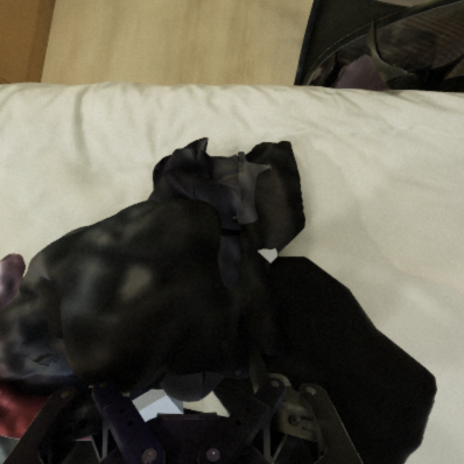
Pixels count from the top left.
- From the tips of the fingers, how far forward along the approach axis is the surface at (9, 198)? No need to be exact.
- 19 cm
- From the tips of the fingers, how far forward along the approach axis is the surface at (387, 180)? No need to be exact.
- 5 cm
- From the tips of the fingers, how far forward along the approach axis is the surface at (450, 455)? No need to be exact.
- 4 cm
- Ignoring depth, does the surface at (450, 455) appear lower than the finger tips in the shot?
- Yes
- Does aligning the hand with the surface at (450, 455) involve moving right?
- Yes
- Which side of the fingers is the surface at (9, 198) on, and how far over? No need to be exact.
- Left: 33 cm
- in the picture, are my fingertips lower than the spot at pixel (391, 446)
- No
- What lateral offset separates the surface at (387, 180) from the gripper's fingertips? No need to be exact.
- Right: 21 cm
